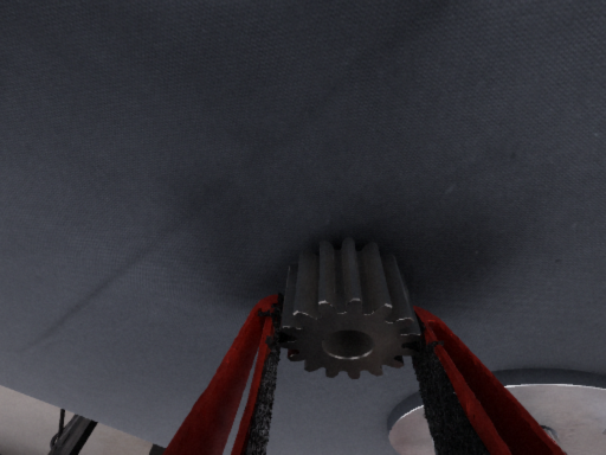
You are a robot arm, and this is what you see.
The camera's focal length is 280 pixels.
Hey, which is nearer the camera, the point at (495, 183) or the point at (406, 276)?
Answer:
The point at (495, 183), it seems.
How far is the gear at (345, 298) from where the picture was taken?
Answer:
Depth: 77 millimetres.
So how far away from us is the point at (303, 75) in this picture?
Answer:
Roughly 67 millimetres from the viewpoint.
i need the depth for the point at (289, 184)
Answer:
It's roughly 84 millimetres from the lens.
